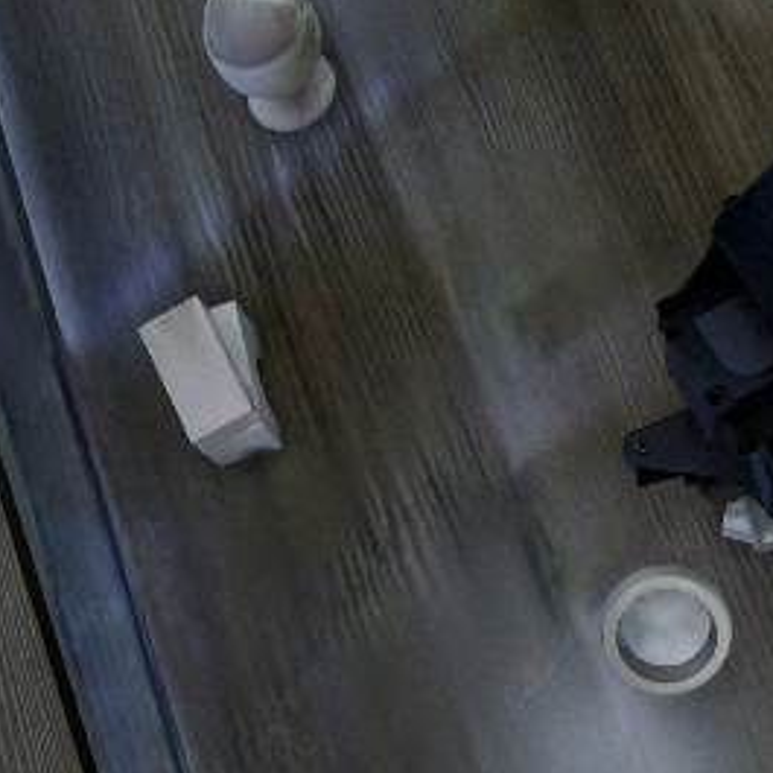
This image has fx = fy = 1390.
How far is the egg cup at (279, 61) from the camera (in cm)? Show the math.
Real size ≈ 4.2 cm
Opposite edges: (233, 87), (320, 39)
Apparent size = sqrt((320 - 233)^2 + (87 - 39)^2) = 99 px
Distance = focal length * real size / apparent size = 1390 * 4.2 / 99 = 59.0 cm
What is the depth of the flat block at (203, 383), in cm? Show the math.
Real size ≈ 6.0 cm
Opposite edges: (168, 312), (230, 437)
Apparent size = sqrt((230 - 168)^2 + (437 - 312)^2) = 140 px
Distance = focal length * real size / apparent size = 1390 * 6.0 / 140 = 59.6 cm
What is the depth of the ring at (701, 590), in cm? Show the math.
Real size ≈ 4.1 cm
Opposite edges: (601, 630), (731, 630)
Apparent size = 731 - 601 = 130 px
Distance = focal length * real size / apparent size = 1390 * 4.1 / 130 = 43.8 cm
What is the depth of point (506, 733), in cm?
55.8
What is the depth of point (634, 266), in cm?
58.9
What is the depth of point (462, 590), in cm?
57.5
